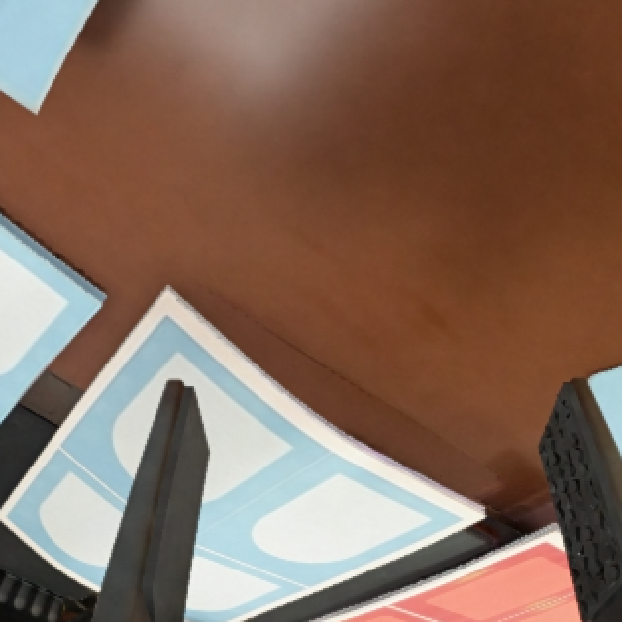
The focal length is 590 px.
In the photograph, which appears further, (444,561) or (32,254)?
(444,561)

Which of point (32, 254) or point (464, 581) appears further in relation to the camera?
point (464, 581)

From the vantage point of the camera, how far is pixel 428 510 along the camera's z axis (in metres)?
0.303

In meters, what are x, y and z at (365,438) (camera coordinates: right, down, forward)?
(0.030, 0.070, 0.316)

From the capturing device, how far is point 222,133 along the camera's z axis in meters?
0.208

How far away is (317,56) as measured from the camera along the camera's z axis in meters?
0.187

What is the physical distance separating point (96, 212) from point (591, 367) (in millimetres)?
244

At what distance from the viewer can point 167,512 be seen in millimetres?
102

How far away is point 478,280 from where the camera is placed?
243mm

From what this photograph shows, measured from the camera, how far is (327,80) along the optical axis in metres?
0.193

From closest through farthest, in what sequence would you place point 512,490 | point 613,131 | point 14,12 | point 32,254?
1. point 14,12
2. point 613,131
3. point 32,254
4. point 512,490

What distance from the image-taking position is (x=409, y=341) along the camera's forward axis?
10.55 inches

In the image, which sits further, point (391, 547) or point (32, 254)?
point (391, 547)

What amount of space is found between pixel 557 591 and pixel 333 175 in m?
0.347

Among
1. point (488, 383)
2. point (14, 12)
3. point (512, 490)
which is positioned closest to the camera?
point (14, 12)

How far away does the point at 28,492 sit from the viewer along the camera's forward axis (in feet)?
1.199

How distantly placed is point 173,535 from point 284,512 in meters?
0.218

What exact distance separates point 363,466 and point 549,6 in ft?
0.709

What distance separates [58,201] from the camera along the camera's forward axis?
23.0cm

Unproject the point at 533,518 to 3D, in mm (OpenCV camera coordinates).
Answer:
(152, 142, 366)

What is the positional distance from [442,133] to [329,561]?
0.890 ft

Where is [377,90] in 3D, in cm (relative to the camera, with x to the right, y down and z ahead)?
(2.3, -7.7, 19.4)

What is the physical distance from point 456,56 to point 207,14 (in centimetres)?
8.6
